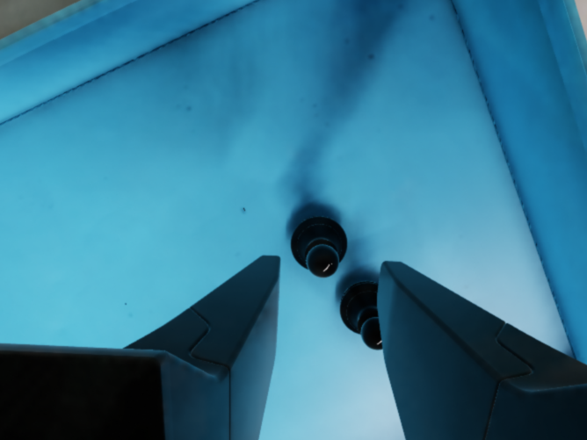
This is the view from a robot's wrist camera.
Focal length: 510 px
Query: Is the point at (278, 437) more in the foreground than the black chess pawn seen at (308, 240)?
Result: No
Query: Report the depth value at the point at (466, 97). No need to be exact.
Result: Looks like 14 centimetres.
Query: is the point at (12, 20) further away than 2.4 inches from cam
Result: Yes
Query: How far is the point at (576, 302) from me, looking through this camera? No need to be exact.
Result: Close to 14 centimetres.
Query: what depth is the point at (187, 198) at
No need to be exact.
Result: Estimated at 14 centimetres.
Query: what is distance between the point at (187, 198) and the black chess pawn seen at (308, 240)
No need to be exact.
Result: About 4 centimetres apart.
